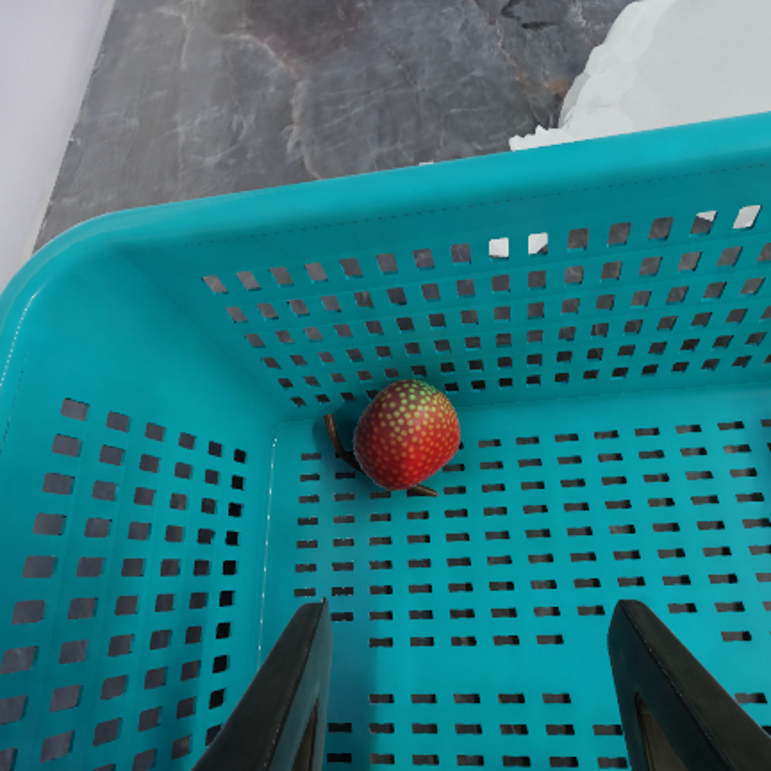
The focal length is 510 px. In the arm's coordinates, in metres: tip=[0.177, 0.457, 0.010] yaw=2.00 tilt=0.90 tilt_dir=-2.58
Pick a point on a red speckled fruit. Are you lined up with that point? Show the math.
Red speckled fruit: pixel (382, 438)
Going straight down, the gripper lands at: (488, 604)
Error right in the picture ≈ -0.032 m
Error up in the picture ≈ 0.055 m
Picture right, in the arm's axes = (cos(yaw), sin(yaw)) = (cos(2.00), sin(2.00)) = (-0.416, 0.909)
Picture up, in the arm's axes = (-sin(yaw), cos(yaw)) = (-0.909, -0.416)
Move = error right × picture right + error up × picture up = -0.032 × (-0.416, 0.909) + 0.055 × (-0.909, -0.416) = (-0.037, -0.052) m
Target = tip + move = (0.177, 0.457) + (-0.037, -0.052) = (0.140, 0.405) m
Distance to move = √((-0.037)² + (-0.052)²) = 0.064 m
Lined up (within 0.02 m)? 0.064 ≥ 0.02, so no
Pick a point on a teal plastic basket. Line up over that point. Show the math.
Teal plastic basket: pixel (143, 313)
Going straight down, the gripper lands at: (488, 604)
Error right in the picture ≈ -0.100 m
Error up in the picture ≈ 0.087 m
Picture right, in the arm's axes = (cos(yaw), sin(yaw)) = (cos(2.00), sin(2.00)) = (-0.416, 0.909)
Picture up, in the arm's axes = (-sin(yaw), cos(yaw)) = (-0.909, -0.416)
Move = error right × picture right + error up × picture up = -0.100 × (-0.416, 0.909) + 0.087 × (-0.909, -0.416) = (-0.037, -0.127) m
Target = tip + move = (0.177, 0.457) + (-0.037, -0.127) = (0.140, 0.330) m
Distance to move = √((-0.037)² + (-0.127)²) = 0.132 m
Lined up to begin with (within 0.02 m)? 0.132 ≥ 0.02, so no
